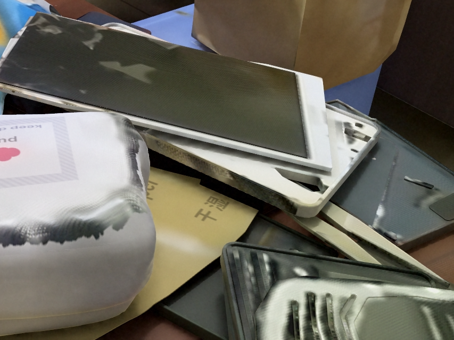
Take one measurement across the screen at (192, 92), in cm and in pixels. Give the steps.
Real size ≈ 17.0 cm
Edges: (5, 47), (327, 125)
Apparent size = √((327 - 5)² + (125 - 47)²) = 331 px
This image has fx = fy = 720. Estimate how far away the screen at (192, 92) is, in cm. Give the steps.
Depth = focal length · real size / apparent size = 720 · 17.0 / 331 = 37.0 cm
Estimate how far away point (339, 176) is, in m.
0.336
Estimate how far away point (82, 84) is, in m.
0.354
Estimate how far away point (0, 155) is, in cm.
25.0
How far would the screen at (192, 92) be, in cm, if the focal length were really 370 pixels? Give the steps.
Depth = focal length · real size / apparent size = 370 · 17.0 / 331 = 19.0 cm
